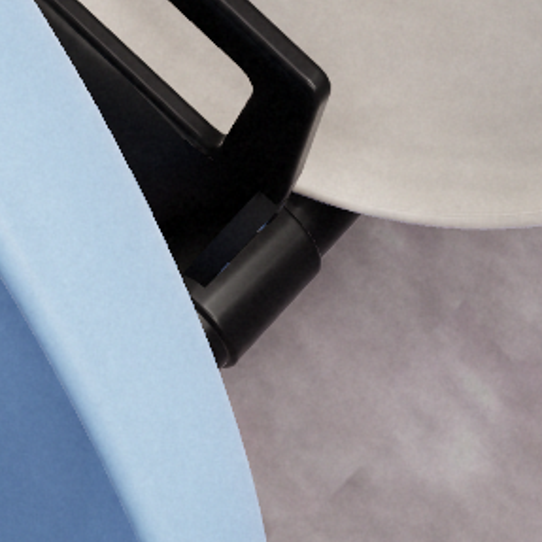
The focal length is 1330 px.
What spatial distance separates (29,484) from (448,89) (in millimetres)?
132

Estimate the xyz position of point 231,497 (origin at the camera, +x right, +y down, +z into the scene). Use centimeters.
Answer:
(-0.3, 1.5, 9.2)

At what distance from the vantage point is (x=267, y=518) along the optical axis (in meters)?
0.275

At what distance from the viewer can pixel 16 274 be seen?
0.075 meters

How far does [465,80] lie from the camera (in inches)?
9.74

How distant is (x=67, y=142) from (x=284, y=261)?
0.590 feet

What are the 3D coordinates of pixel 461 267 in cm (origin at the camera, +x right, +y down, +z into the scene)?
(4.3, -0.1, 30.1)

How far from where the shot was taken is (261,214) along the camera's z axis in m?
0.248

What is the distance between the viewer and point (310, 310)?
28.9cm

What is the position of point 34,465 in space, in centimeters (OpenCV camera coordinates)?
(-2.5, 2.1, 14.4)

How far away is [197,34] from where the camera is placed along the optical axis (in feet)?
0.897

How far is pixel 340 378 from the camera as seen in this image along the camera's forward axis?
287 millimetres

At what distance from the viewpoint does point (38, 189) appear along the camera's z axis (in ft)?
0.251

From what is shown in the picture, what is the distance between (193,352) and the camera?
0.089m
